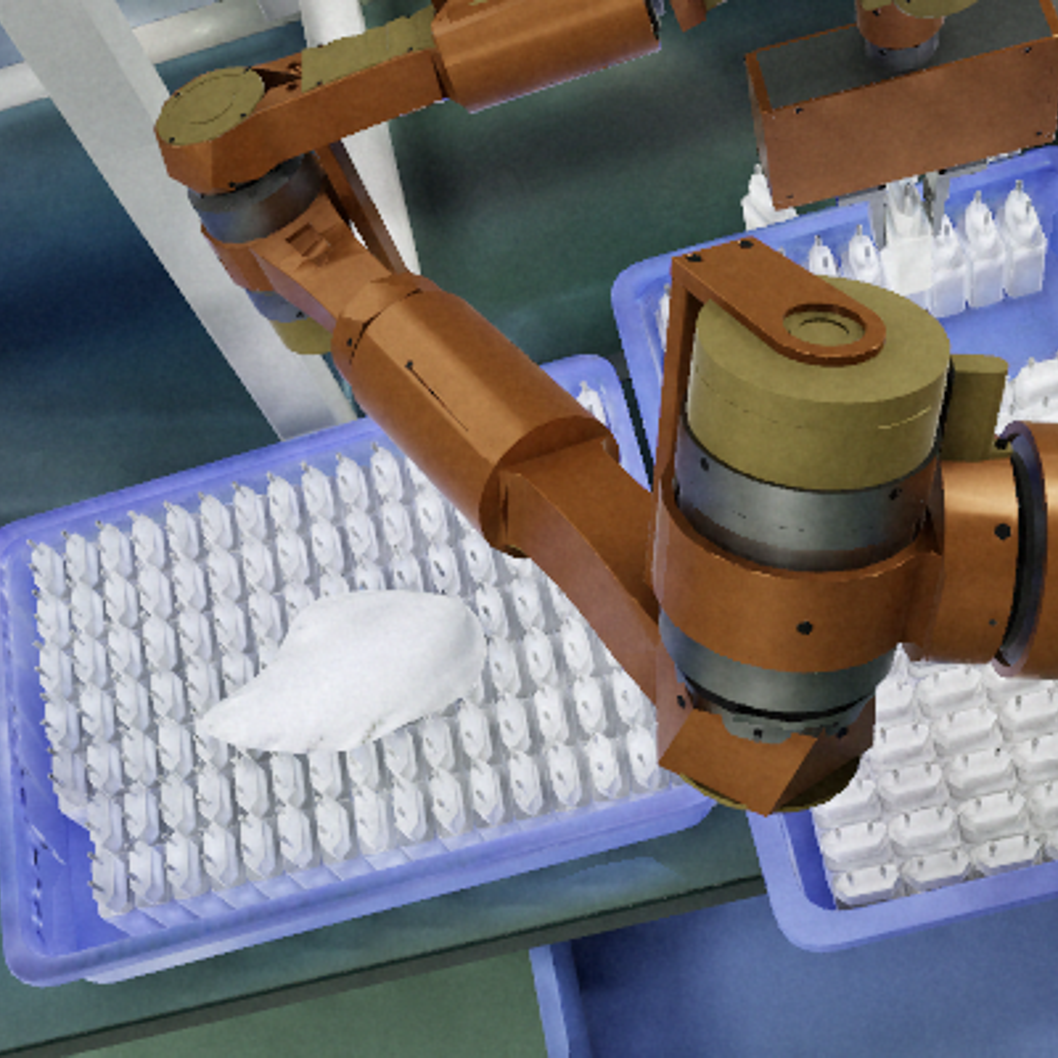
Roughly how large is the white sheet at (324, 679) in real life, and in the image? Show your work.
Actual span ≈ 18.5 cm
Endpoints: (210, 735), (470, 610)
Apparent span = √((470 - 210)² + (735 - 610)²) = 288 px
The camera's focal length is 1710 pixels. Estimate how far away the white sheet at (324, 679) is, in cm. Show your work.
Depth = focal length × actual span / apparent span = 1710 × 18.5 / 288 = 109.8 cm
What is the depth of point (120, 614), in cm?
114.3
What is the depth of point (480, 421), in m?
0.669
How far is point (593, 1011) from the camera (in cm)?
116.0
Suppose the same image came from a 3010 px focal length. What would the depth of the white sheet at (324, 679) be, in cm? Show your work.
Depth = focal length × actual span / apparent span = 3010 × 18.5 / 288 = 193.4 cm
